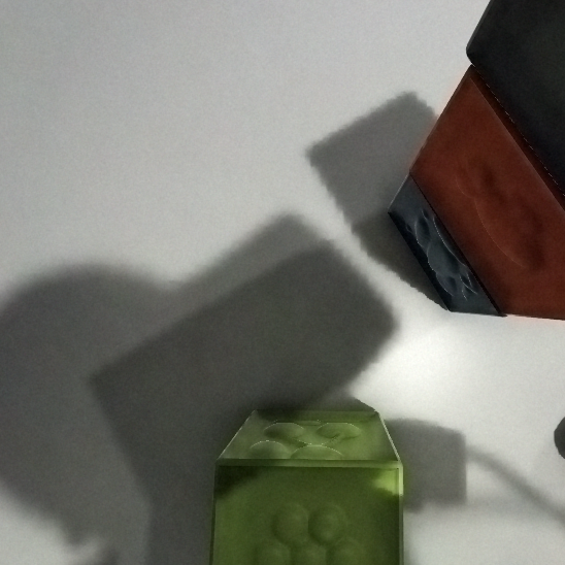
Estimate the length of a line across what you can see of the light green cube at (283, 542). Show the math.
Physical span ~ 5.3 cm
Edges: (210, 542), (404, 542)
Span in pixels = 404 - 210 = 194 px
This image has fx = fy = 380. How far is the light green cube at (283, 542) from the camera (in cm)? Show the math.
Distance from the camera = focal length * physical span / span in pixels = 380 * 5.3 / 194 = 10.4 cm
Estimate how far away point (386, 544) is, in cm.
10.6
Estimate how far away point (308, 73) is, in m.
0.180
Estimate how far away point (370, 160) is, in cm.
17.5
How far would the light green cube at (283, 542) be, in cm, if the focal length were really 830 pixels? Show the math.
Distance from the camera = focal length * physical span / span in pixels = 830 * 5.3 / 194 = 22.7 cm
